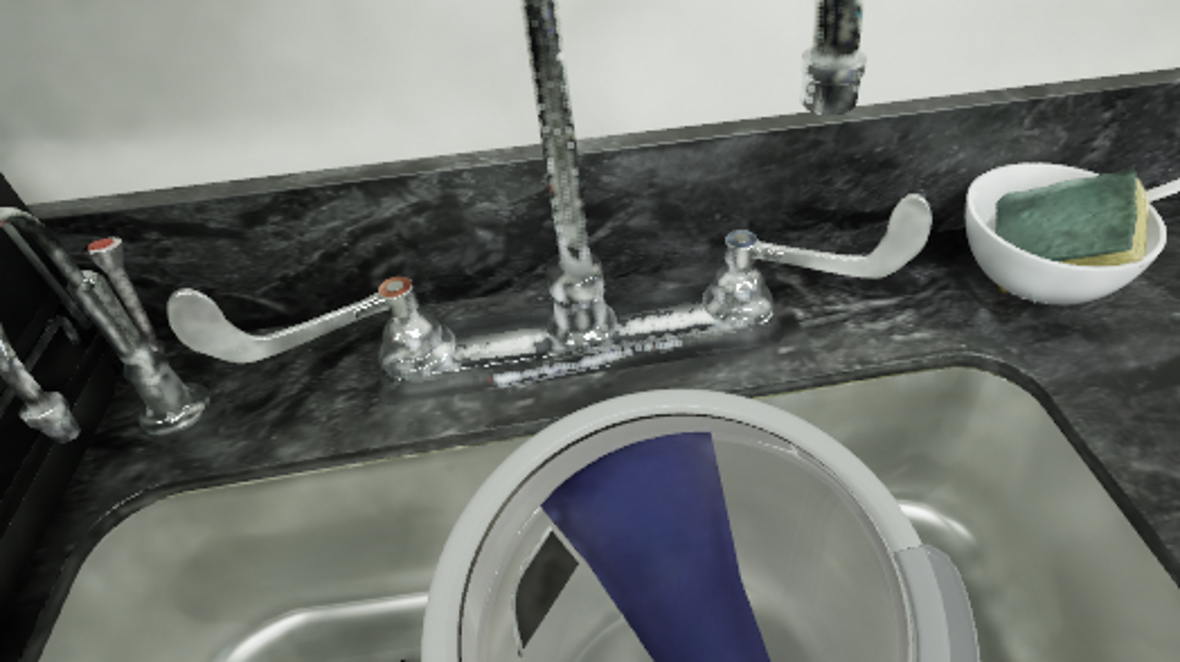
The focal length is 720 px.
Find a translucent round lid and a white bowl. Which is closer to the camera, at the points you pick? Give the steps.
Translucent round lid: pixel (588, 649), depth ~ 12.9 cm
White bowl: pixel (1048, 282), depth ~ 43.4 cm
Depths: 12.9 < 43.4
Closer to the camera: translucent round lid
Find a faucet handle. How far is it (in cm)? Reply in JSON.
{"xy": [192, 327], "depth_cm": 33.8}
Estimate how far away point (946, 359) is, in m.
0.444
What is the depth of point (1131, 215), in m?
0.428
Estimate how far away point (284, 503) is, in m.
0.412
